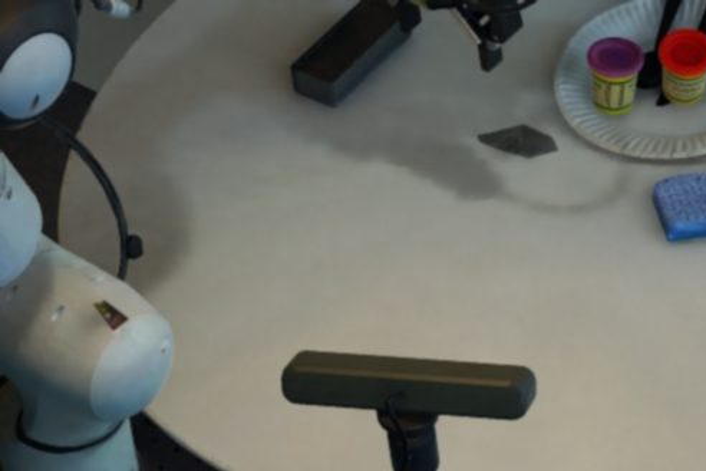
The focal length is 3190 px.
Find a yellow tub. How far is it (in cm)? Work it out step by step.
Location: (603, 88)
Edge pixels: (591, 90), (634, 94)
Size in the image = sqrt((634 - 591)^2 + (94 - 90)^2) = 43 px
Physical size: about 3.9 cm
Distance = focal length * physical size / size in the image = 3190 * 3.9 / 43 = 289.3 cm
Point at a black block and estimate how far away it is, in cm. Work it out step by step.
Location: (325, 65)
Edge pixels: (328, 31), (370, 75)
Size in the image = sqrt((370 - 328)^2 + (75 - 31)^2) = 61 px
Physical size: about 5.8 cm
Distance = focal length * physical size / size in the image = 3190 * 5.8 / 61 = 303.3 cm
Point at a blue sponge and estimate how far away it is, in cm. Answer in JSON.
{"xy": [679, 210], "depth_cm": 278.2}
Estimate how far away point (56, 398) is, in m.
2.476
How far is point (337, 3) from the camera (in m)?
3.064
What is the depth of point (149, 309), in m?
2.476
